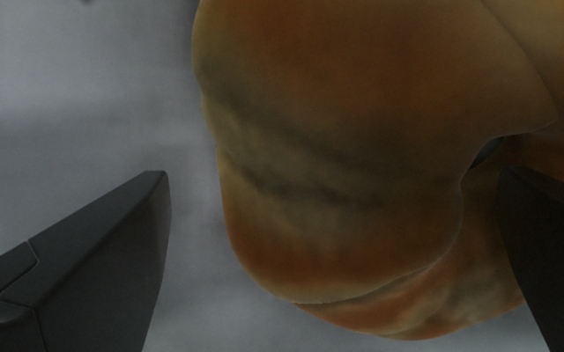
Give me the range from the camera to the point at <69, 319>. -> 7 cm
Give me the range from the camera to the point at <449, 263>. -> 12 cm
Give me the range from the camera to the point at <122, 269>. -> 8 cm
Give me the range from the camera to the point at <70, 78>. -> 13 cm
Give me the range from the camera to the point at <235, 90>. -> 9 cm
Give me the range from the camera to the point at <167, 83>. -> 13 cm
